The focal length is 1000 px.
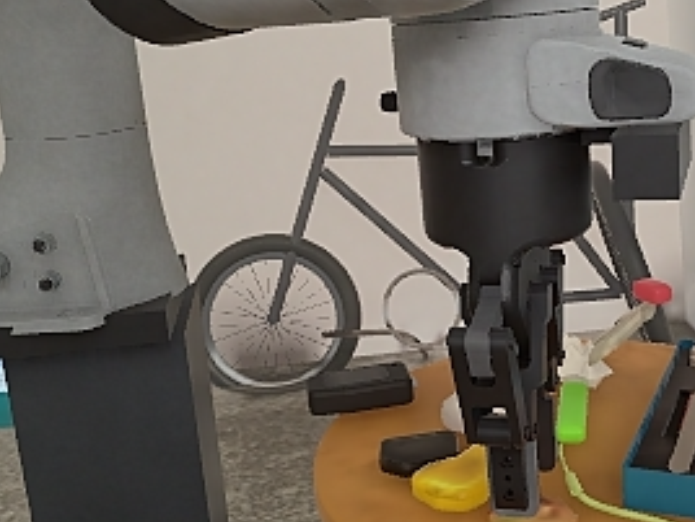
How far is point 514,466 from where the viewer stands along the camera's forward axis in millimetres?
434

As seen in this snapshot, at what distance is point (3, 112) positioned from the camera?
79.5 centimetres

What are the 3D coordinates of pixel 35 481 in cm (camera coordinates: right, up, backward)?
(-24.8, -17.7, -83.6)

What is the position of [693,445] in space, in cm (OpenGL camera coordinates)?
(17.7, -9.4, -49.7)

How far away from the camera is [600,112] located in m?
0.378

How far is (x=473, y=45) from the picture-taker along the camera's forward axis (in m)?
0.380

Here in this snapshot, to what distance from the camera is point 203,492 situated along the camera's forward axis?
2.786 ft

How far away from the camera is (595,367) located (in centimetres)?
60.7

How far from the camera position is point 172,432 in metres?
0.833

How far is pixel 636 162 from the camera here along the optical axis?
367 mm

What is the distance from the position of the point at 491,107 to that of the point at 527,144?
23 mm
